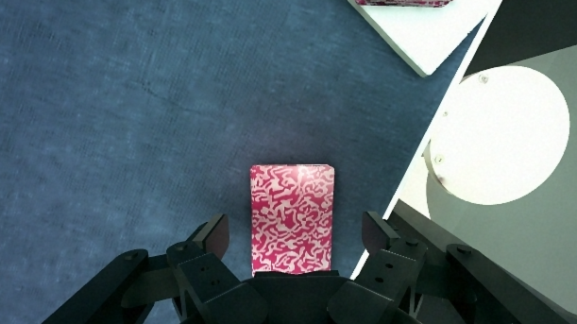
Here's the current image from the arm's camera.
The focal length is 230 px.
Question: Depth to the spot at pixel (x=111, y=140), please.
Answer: Looks like 167 millimetres.

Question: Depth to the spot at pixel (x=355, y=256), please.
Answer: Looks like 179 millimetres.

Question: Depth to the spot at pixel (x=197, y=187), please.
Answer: Looks like 172 millimetres.

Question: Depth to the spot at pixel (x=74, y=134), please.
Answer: Looks like 167 millimetres.

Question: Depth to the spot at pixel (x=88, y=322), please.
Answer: Looks like 64 millimetres.

